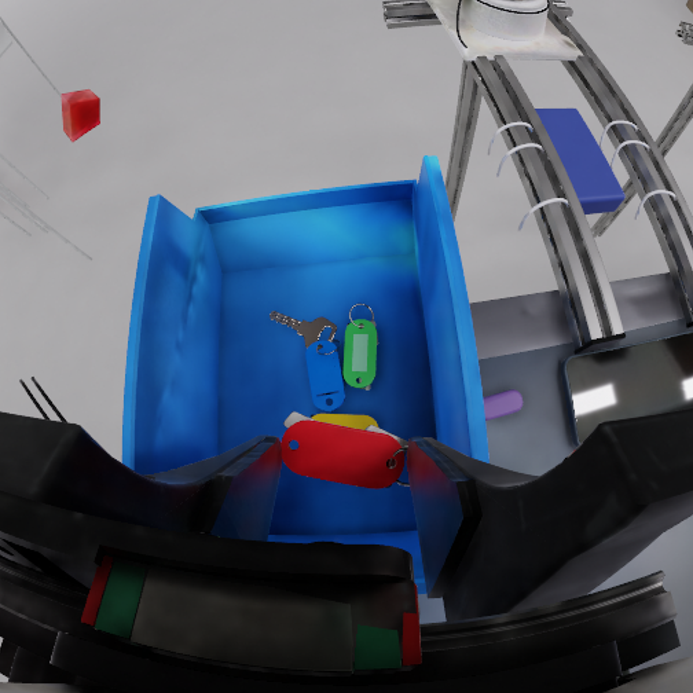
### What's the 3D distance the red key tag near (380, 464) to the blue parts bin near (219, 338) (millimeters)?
It comes to 186 millimeters.

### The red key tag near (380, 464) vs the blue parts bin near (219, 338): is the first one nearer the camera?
yes

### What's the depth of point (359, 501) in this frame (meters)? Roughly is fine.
It's 0.26 meters away.

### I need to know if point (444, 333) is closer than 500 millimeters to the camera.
yes

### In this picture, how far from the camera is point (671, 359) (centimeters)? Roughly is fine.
Its depth is about 25 centimeters.

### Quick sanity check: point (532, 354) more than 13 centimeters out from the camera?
yes

